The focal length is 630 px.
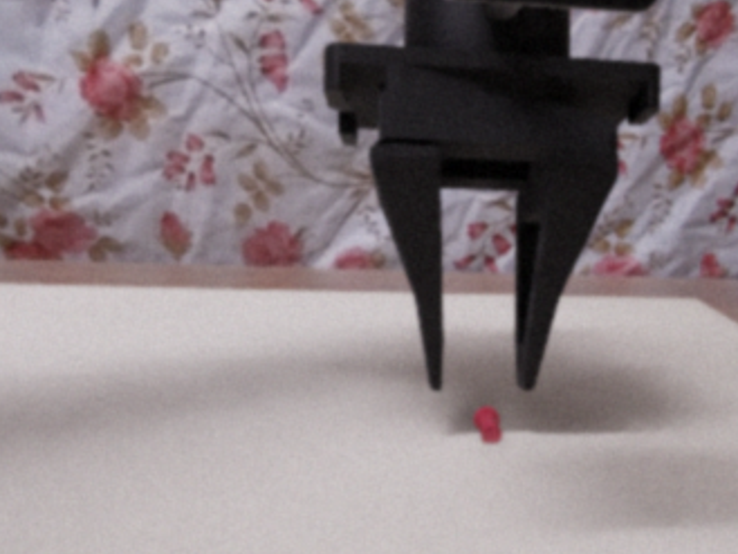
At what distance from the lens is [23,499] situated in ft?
0.581

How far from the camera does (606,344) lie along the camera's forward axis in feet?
1.045

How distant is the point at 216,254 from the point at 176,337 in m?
0.382

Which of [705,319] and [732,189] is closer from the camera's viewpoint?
[705,319]

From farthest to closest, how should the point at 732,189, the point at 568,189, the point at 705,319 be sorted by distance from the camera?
1. the point at 732,189
2. the point at 705,319
3. the point at 568,189

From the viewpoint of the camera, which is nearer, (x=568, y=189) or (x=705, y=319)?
(x=568, y=189)

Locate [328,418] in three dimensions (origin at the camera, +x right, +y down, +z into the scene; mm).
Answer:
(-12, 50, 226)

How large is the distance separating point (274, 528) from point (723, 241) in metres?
0.669

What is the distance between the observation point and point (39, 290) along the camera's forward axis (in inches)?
18.63

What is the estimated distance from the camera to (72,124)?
0.679 meters

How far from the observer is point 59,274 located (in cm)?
63.3

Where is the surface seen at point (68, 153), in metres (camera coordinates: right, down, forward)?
(-0.286, -0.119, 0.689)

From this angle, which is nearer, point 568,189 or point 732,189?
point 568,189

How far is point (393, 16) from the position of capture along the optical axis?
0.652 meters

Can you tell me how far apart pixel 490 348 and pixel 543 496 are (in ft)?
0.497

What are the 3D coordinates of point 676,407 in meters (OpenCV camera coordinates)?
(0.119, 0.051, 0.227)

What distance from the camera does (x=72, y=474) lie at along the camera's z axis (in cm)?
19.0

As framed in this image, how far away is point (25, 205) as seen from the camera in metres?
0.711

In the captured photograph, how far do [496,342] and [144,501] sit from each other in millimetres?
198

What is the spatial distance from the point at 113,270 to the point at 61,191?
108 mm

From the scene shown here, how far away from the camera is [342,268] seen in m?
0.709

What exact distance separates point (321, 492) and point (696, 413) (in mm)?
143

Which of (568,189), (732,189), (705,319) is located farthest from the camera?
(732,189)
